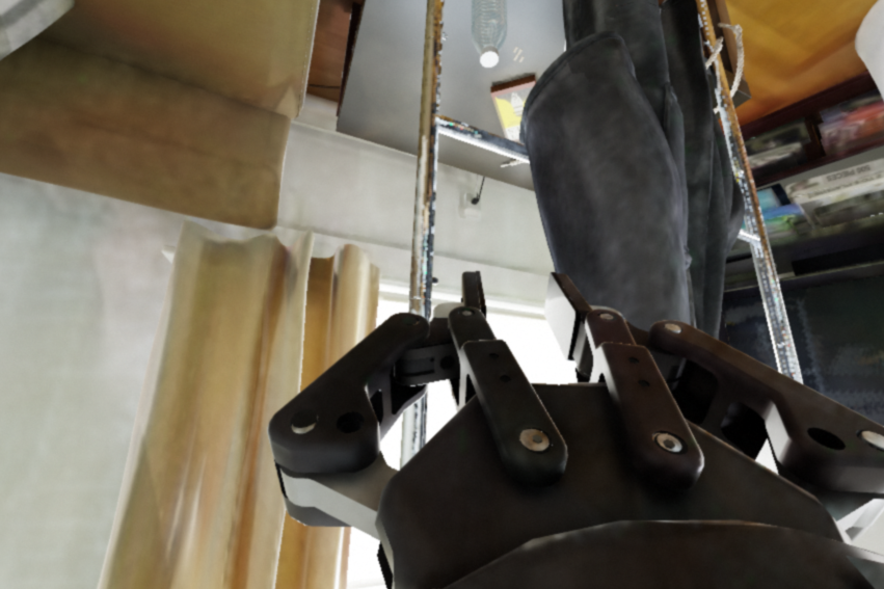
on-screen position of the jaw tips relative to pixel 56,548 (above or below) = above
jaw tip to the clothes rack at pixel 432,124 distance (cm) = 34.3
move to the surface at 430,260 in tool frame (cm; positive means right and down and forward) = (-4.7, 7.1, 21.8)
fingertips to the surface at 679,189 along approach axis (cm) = 13.5
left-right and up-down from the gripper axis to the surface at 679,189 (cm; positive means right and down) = (14.1, -2.0)
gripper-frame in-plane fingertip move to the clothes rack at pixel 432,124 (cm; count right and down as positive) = (-4.9, -5.6)
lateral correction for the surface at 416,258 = left
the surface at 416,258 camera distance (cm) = 39.6
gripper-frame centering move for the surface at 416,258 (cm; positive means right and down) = (-6.2, 6.8)
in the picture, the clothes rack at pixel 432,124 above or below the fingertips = above
